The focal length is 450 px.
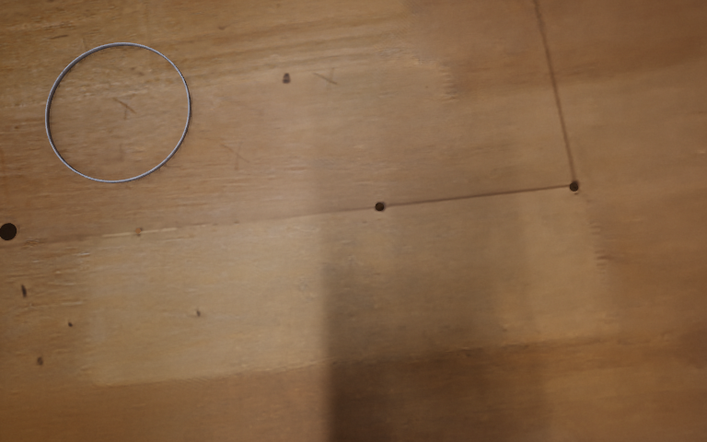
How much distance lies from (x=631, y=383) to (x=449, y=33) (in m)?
0.20

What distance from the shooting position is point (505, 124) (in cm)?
23.8

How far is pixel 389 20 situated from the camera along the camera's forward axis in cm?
24.8

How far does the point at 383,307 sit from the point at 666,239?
0.15 metres

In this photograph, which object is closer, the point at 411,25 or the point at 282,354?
the point at 282,354

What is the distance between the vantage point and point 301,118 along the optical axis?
241 mm

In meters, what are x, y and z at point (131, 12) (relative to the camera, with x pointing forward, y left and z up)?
(0.251, 0.125, 0.118)

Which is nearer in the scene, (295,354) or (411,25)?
(295,354)

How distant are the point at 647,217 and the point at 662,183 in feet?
0.07

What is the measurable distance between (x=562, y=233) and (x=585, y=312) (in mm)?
41

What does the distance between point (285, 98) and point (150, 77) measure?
0.08 meters

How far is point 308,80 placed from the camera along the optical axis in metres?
0.24

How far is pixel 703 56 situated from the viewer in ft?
0.79

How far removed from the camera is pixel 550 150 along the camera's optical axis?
0.774ft

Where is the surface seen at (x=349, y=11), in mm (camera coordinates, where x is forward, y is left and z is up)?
(249, 2, 117)

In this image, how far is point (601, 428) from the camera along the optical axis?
21.6 cm

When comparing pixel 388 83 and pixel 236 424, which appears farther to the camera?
pixel 388 83

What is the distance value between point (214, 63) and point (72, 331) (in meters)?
0.16

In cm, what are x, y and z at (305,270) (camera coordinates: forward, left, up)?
(22.9, 2.5, -2.5)

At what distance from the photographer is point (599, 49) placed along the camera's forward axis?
9.57 inches

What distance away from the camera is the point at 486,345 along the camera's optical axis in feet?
0.73
